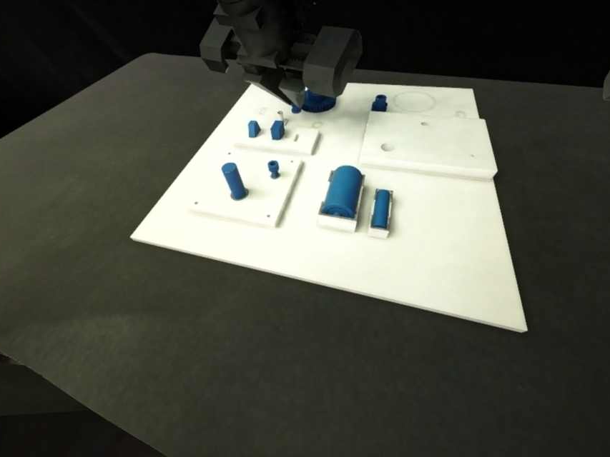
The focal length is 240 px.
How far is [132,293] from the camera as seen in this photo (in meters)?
0.233

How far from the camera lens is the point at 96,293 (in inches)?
9.25

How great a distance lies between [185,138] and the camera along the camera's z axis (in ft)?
1.244

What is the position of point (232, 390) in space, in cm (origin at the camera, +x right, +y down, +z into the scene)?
(-5.5, 12.4, 18.3)

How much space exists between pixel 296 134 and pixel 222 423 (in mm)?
327

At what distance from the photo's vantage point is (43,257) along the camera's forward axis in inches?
10.39

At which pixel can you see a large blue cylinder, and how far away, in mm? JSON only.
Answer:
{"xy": [347, 194], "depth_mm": 239}

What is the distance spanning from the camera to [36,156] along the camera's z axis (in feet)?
1.239

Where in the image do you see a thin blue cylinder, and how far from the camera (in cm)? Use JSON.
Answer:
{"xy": [380, 206], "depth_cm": 25.0}

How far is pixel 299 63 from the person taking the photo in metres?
0.251

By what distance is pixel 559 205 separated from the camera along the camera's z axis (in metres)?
0.264

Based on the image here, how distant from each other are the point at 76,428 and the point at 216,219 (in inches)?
12.63

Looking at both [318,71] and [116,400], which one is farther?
[318,71]

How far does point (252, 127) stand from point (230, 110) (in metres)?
0.109

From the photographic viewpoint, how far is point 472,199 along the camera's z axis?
0.267 metres

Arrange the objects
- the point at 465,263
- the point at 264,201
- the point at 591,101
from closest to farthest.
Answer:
1. the point at 465,263
2. the point at 264,201
3. the point at 591,101

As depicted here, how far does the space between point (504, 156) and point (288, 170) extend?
275 mm

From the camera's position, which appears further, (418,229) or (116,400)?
(418,229)

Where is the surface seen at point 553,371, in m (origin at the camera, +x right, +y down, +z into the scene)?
(0.181, 0.104, 0.180)
